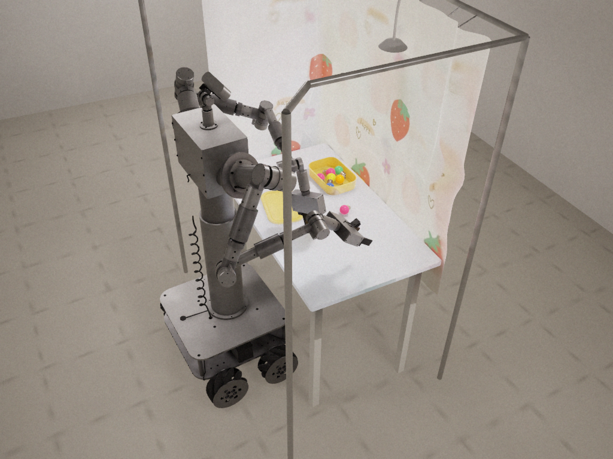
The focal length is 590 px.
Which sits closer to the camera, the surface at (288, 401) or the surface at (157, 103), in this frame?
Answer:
I'd say the surface at (288, 401).
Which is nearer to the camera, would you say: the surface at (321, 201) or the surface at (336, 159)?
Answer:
The surface at (321, 201), I think.
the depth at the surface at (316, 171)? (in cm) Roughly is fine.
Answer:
The surface at (316, 171) sits about 289 cm away.
